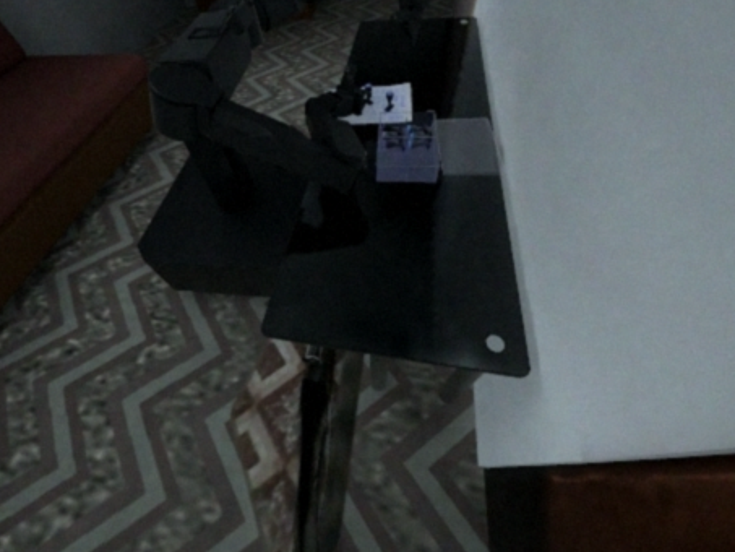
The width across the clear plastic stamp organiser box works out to 0.16 metres.
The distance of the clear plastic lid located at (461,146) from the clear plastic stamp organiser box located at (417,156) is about 0.12 metres.
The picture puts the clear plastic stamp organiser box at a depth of 0.90 metres.
